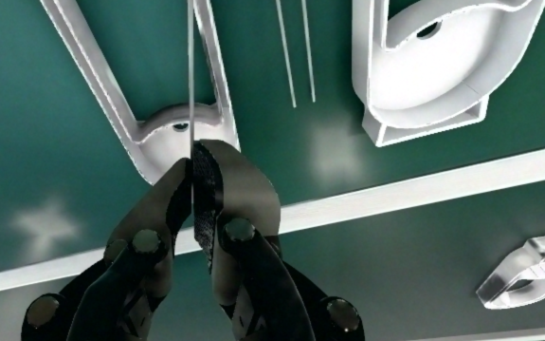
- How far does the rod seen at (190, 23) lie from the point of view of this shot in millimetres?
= 79
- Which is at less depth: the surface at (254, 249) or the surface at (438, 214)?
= surface at (254, 249)
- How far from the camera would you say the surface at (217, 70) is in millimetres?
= 135
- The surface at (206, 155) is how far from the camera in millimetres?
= 90
